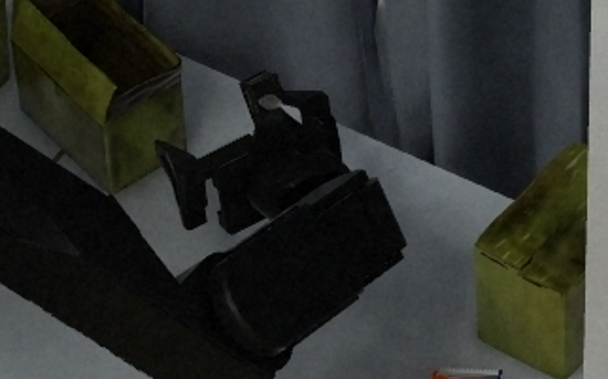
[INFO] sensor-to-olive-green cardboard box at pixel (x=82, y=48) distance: 4.67 m
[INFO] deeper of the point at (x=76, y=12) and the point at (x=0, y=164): The point at (x=76, y=12)
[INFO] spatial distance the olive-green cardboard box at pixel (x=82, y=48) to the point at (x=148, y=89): 0.16 m
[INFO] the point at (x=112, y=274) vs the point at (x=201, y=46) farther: The point at (x=201, y=46)
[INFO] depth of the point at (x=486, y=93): 4.54 m
